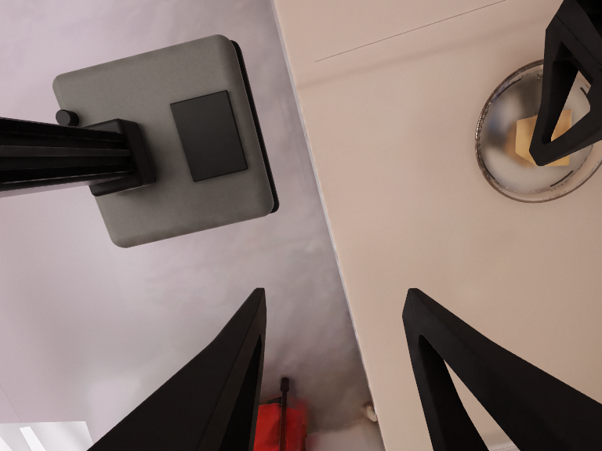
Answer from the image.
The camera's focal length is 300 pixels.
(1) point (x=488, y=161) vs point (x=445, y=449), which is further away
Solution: point (x=488, y=161)
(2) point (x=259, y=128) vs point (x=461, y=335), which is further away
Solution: point (x=259, y=128)
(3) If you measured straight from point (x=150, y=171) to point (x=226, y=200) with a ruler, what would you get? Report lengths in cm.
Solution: 20.2
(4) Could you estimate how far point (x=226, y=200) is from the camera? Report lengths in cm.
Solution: 81.7
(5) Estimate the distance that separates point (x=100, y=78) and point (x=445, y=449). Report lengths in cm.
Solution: 94.8
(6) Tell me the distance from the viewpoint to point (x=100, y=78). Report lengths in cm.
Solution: 74.6
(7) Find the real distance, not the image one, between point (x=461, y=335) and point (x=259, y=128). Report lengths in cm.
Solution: 87.5
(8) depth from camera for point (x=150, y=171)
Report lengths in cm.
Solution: 77.6
